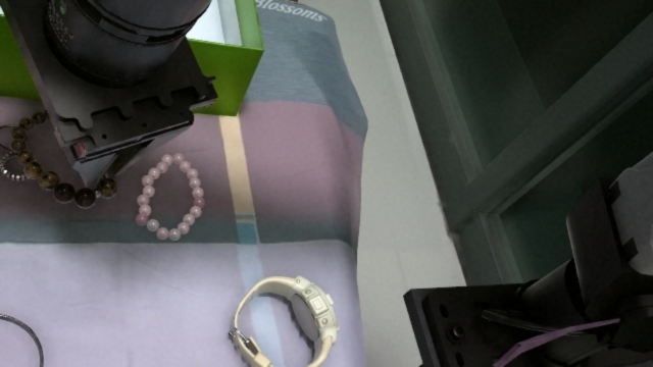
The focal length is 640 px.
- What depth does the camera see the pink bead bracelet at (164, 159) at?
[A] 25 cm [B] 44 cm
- B
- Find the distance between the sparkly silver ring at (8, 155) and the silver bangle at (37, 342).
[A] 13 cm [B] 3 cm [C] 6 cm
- A
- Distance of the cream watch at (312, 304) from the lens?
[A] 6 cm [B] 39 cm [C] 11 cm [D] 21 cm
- B
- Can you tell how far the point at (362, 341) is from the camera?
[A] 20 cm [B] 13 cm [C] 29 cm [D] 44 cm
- D
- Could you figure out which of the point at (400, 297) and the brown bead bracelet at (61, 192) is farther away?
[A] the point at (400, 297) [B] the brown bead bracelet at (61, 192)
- A
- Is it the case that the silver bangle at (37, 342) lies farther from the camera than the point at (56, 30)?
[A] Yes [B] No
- A
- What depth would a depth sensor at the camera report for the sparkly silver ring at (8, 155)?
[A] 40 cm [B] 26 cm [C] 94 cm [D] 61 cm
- A
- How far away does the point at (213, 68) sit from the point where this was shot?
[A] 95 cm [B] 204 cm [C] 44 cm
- C
